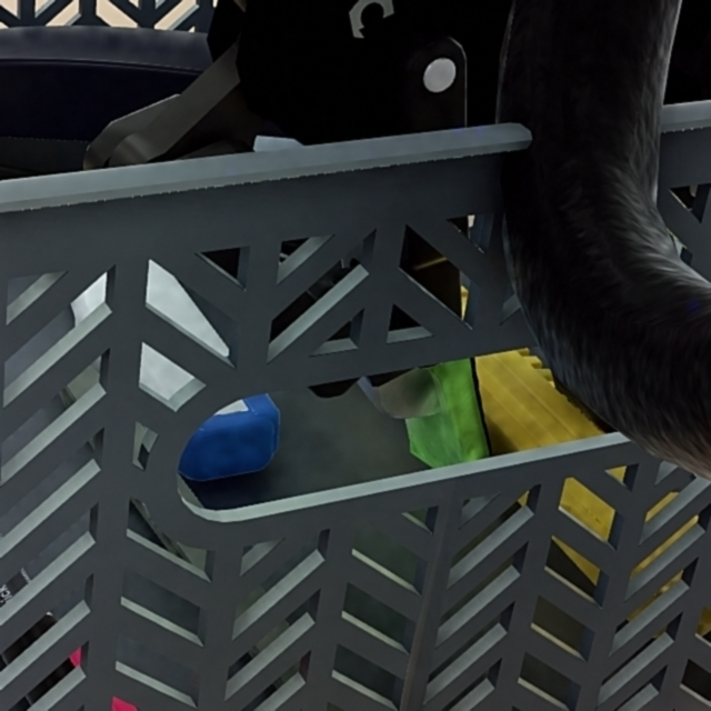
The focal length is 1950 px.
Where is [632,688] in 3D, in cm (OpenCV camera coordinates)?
(4.6, 5.5, 32.5)

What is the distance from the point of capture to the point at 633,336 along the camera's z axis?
0.680ft

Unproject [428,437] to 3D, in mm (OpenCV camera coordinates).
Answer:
(14, 16, 388)

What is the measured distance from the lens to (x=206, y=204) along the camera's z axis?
22.7cm

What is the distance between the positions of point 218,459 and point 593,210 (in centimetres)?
17.1

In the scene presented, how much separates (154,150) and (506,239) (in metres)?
0.088

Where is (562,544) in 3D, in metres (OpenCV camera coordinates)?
(0.040, 0.036, 0.374)

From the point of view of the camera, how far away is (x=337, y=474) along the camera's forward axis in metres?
0.401

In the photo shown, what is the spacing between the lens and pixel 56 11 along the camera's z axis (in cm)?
52.8

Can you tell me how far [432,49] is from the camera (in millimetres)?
315

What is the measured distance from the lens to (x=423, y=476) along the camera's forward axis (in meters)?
0.274

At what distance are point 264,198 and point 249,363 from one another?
2.4cm

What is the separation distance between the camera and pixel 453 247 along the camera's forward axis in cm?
24.9

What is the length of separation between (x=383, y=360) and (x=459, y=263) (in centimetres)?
1.6

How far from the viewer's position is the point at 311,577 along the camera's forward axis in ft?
0.894

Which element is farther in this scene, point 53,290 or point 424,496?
point 424,496

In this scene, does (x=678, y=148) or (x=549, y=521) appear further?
(x=549, y=521)

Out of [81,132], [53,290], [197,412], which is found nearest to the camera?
[53,290]

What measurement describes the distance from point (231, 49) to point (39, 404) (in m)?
0.106

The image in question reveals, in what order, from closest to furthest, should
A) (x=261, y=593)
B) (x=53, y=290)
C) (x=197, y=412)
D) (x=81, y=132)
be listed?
(x=53, y=290), (x=197, y=412), (x=261, y=593), (x=81, y=132)

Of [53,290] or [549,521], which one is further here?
[549,521]

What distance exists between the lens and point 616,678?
32.4 centimetres
